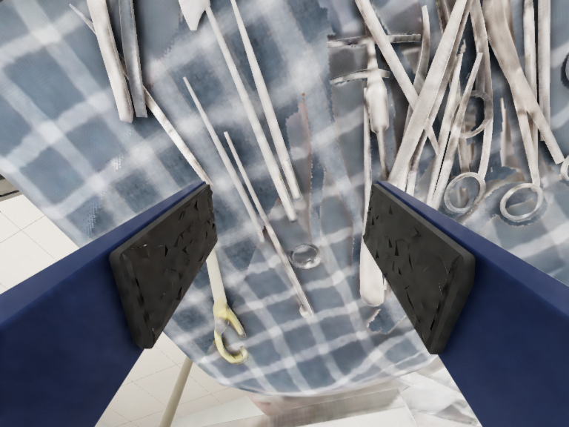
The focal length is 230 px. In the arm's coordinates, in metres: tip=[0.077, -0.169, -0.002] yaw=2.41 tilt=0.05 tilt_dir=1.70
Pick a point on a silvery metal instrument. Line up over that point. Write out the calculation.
Silvery metal instrument: pixel (378, 87)
Spot straight below the gripper: (286, 170)
Offset right in the picture ≈ 0.055 m
Offset up in the picture ≈ 0.049 m
Picture right, in the arm's axes = (cos(yaw), sin(yaw)) = (cos(2.41), sin(2.41)) = (-0.744, 0.668)
Picture up, in the arm's axes = (-sin(yaw), cos(yaw)) = (-0.668, -0.744)
Move = offset right × picture right + offset up × picture up = 0.055 × (-0.744, 0.668) + 0.049 × (-0.668, -0.744) = (-0.074, 0.000) m
Goal = tip + move = (0.077, -0.169) + (-0.074, 0.000) = (0.003, -0.169) m
Distance to move = √((-0.074)² + 0.000²) = 0.074 m
Already lined up (within 0.02 m)? 0.074 ≥ 0.02, so no
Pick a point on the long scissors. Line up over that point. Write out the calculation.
Long scissors: pixel (516, 78)
Spot straight below the gripper: (286, 170)
Offset right in the picture ≈ 0.139 m
Offset up in the picture ≈ 0.053 m
Picture right, in the arm's axes = (cos(yaw), sin(yaw)) = (cos(2.41), sin(2.41)) = (-0.744, 0.668)
Picture up, in the arm's axes = (-sin(yaw), cos(yaw)) = (-0.668, -0.744)
Move = offset right × picture right + offset up × picture up = 0.139 × (-0.744, 0.668) + 0.053 × (-0.668, -0.744) = (-0.139, 0.053) m
Goal = tip + move = (0.077, -0.169) + (-0.139, 0.053) = (-0.062, -0.116) m
Distance to move = √((-0.139)² + 0.053²) = 0.149 m
Already lined up (within 0.02 m)? 0.149 ≥ 0.02, so no
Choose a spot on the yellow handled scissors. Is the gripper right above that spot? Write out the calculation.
Yellow handled scissors: pixel (219, 305)
Spot straight below the gripper: (286, 170)
Offset right in the picture ≈ -0.062 m
Offset up in the picture ≈ -0.124 m
Picture right, in the arm's axes = (cos(yaw), sin(yaw)) = (cos(2.41), sin(2.41)) = (-0.744, 0.668)
Picture up, in the arm's axes = (-sin(yaw), cos(yaw)) = (-0.668, -0.744)
Move = offset right × picture right + offset up × picture up = -0.062 × (-0.744, 0.668) + (-0.124) × (-0.668, -0.744) = (0.129, 0.051) m
Goal = tip + move = (0.077, -0.169) + (0.129, 0.051) = (0.206, -0.118) m
Distance to move = √(0.129² + 0.051²) = 0.139 m
Lined up (within 0.02 m)? 0.139 ≥ 0.02, so no
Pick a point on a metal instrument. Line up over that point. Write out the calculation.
Metal instrument: pixel (193, 17)
Spot straight below the gripper: (286, 170)
Offset right in the picture ≈ -0.051 m
Offset up in the picture ≈ 0.085 m
Picture right, in the arm's axes = (cos(yaw), sin(yaw)) = (cos(2.41), sin(2.41)) = (-0.744, 0.668)
Picture up, in the arm's axes = (-sin(yaw), cos(yaw)) = (-0.668, -0.744)
Move = offset right × picture right + offset up × picture up = -0.051 × (-0.744, 0.668) + 0.085 × (-0.668, -0.744) = (-0.019, -0.097) m
Goal = tip + move = (0.077, -0.169) + (-0.019, -0.097) = (0.058, -0.266) m
Distance to move = √((-0.019)² + (-0.097)²) = 0.099 m
Already lined up (within 0.02 m)? 0.099 ≥ 0.02, so no
